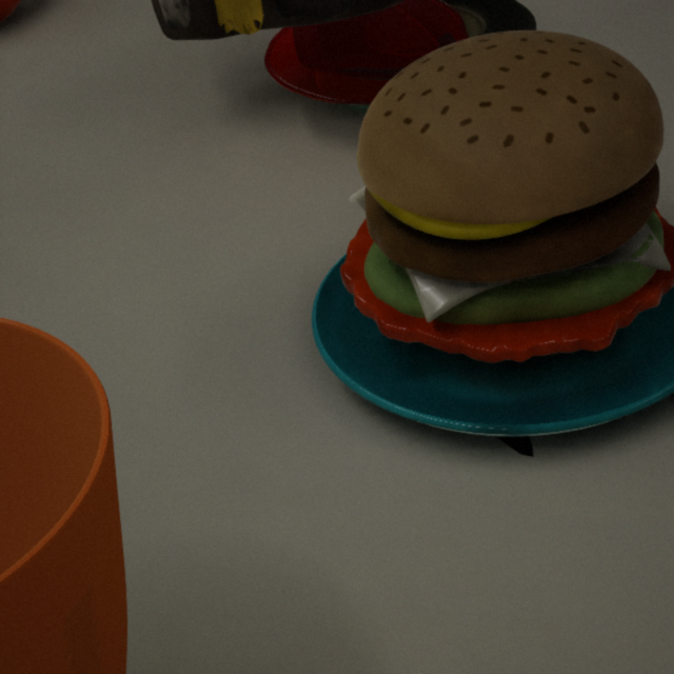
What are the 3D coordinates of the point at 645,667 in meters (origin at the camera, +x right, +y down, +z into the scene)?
(0.056, 0.060, 0.253)

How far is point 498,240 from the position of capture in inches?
11.73

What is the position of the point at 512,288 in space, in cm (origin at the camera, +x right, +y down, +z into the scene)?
(3.9, -1.1, 30.7)

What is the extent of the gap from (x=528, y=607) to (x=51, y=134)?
0.863 feet

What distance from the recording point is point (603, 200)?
0.30 meters

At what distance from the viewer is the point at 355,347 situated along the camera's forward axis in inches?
13.44

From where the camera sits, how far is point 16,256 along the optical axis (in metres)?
0.40

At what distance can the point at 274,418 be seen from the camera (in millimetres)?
324

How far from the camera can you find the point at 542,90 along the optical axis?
29.2cm

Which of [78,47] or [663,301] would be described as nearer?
[663,301]

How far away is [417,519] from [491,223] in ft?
0.21

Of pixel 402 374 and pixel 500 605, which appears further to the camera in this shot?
pixel 402 374

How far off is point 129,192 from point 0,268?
0.164ft

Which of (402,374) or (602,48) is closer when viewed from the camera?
(602,48)

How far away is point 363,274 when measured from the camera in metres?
0.33

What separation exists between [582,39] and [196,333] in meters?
0.12

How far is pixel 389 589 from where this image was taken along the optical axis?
0.28 metres
